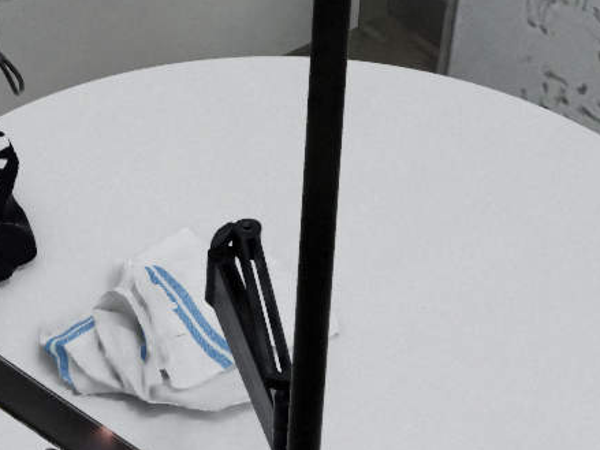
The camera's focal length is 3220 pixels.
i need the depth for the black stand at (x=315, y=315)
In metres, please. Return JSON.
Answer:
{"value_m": 2.50}
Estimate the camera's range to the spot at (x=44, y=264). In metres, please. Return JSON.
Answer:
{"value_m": 3.12}
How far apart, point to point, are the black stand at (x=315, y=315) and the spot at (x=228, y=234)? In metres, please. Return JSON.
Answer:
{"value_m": 0.30}
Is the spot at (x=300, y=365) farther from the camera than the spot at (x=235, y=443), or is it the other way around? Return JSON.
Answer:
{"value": "spot at (x=235, y=443)"}
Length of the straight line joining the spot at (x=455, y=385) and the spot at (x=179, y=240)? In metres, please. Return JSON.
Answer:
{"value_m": 0.33}
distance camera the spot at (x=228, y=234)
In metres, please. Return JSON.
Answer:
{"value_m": 2.78}
